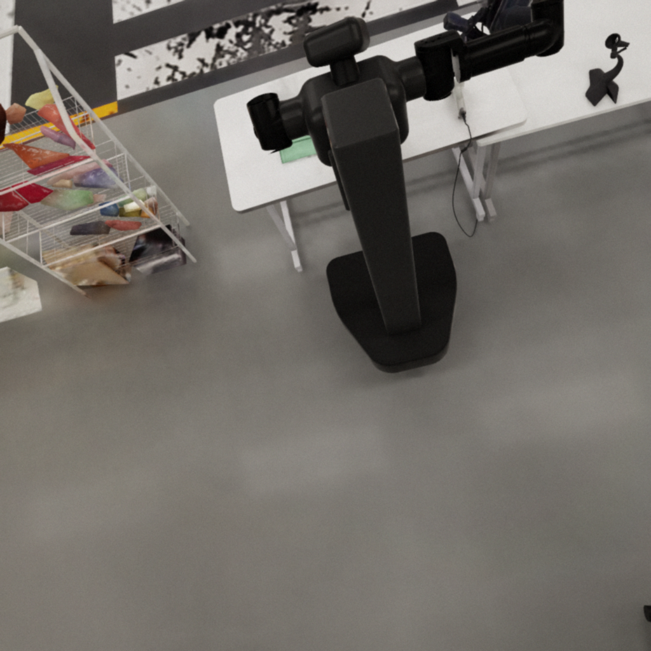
What is the depth value of the black scanner stand at <597, 87>?
About 1.94 m.
Give me the depth of the spot at pixel <14, 110>.
About 2.02 m.
Work out how far the spot at pixel <205, 205> is from the camera's viewpoint.
About 3.03 m.
From the camera, how far is the white wire rack at <138, 201>?
About 2.35 m.
closer to camera: the spot at pixel <342, 140> or the spot at pixel <309, 201>?
The spot at pixel <342, 140>.
Estimate the camera's range to the spot at pixel <643, 417>.
About 2.22 m.
Between the spot at pixel <643, 463> and the spot at pixel <583, 145>, what's closest to the camera?
The spot at pixel <643, 463>.
